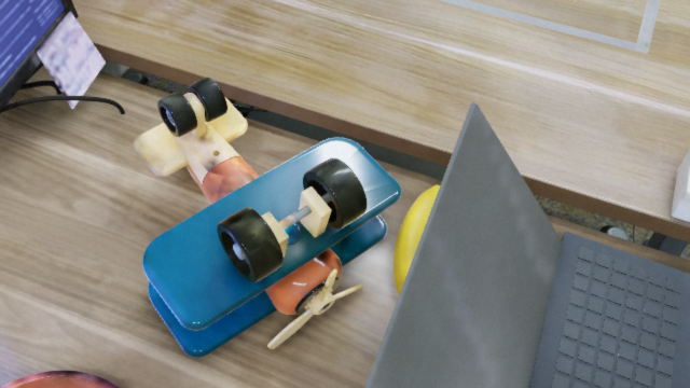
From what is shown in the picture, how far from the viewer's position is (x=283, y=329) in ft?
2.338

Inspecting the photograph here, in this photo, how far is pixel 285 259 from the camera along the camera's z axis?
25.97 inches

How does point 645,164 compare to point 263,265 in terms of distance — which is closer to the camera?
point 263,265

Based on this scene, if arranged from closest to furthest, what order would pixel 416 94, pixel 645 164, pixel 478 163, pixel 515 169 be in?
pixel 478 163 < pixel 515 169 < pixel 645 164 < pixel 416 94

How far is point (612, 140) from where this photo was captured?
32.90 inches

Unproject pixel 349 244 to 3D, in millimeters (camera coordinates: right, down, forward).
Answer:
(5, 52, 764)

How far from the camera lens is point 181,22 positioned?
0.940 metres

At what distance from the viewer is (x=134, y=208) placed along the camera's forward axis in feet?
2.617

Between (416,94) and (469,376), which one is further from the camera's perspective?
(416,94)

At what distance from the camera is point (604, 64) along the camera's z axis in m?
0.918

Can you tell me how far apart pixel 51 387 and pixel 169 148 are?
25.4 cm

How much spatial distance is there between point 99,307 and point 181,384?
0.120m

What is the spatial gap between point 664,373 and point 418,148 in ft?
1.115

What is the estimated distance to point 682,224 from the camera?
30.08 inches

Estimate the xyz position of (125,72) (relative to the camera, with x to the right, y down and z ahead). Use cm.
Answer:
(-64.4, -35.6, 214.7)

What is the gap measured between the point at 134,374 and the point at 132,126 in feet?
1.055

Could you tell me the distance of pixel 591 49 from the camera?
936 millimetres
